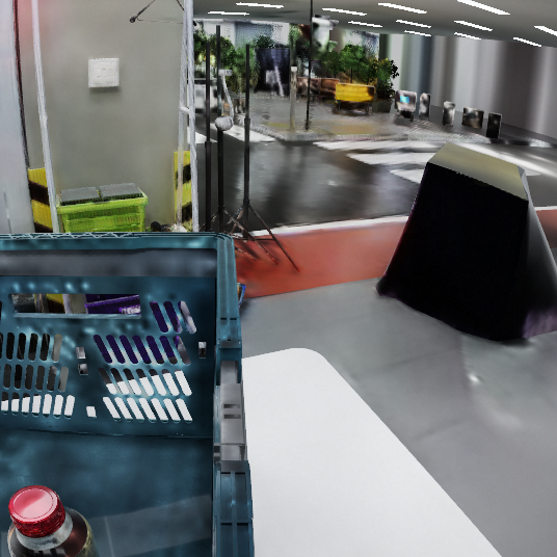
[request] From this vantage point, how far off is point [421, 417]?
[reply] 170 centimeters
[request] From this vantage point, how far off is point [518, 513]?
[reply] 128 centimeters
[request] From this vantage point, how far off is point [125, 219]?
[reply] 170 centimeters
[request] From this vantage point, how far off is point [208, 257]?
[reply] 42 centimeters
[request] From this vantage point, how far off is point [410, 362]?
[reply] 202 centimeters
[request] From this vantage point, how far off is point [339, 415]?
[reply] 58 centimeters
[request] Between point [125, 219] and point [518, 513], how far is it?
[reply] 172 centimeters
